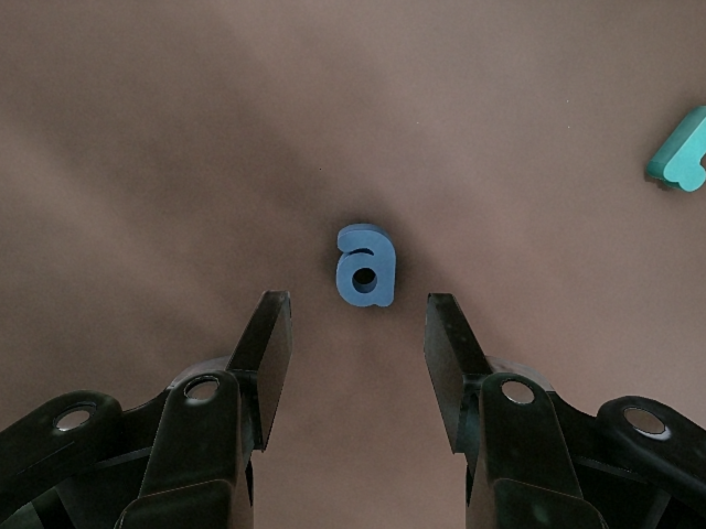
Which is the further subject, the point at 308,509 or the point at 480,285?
the point at 308,509

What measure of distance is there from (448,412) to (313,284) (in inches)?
3.28

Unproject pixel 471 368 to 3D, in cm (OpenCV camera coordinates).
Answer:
(2.4, 2.1, 7.2)

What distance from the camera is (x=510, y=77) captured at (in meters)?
0.119

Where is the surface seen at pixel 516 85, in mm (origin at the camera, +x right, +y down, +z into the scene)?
(55, -61, 120)

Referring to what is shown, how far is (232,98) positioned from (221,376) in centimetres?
9.8

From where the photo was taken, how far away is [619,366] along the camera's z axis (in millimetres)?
168

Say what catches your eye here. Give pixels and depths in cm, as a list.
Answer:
- blue letter [364, 237]: 13.4 cm
- teal letter [669, 159]: 12.2 cm

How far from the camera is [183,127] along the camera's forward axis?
0.414 feet

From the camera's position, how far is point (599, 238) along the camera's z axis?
14.2cm

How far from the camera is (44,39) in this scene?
11.6 centimetres

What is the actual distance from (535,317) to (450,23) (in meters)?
0.121

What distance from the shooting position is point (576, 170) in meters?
0.131

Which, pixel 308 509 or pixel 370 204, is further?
pixel 308 509

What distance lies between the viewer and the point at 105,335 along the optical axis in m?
0.164

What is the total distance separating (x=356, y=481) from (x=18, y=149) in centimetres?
22.0

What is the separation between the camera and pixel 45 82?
12.1cm

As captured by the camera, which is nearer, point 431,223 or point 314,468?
point 431,223
